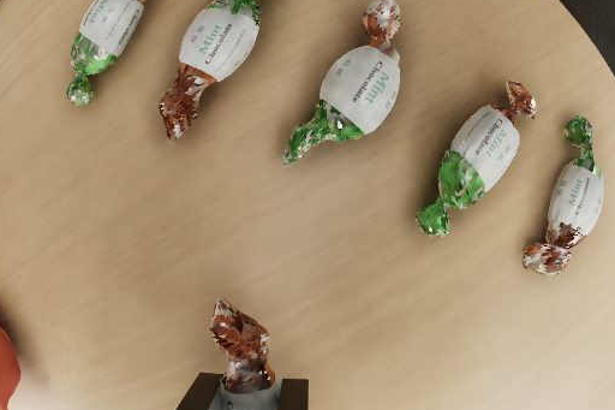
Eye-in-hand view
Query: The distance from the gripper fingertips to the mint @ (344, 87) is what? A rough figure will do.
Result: ~4 inches
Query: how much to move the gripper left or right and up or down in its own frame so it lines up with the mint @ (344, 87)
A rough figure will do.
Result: 1 inch right; 3 inches up
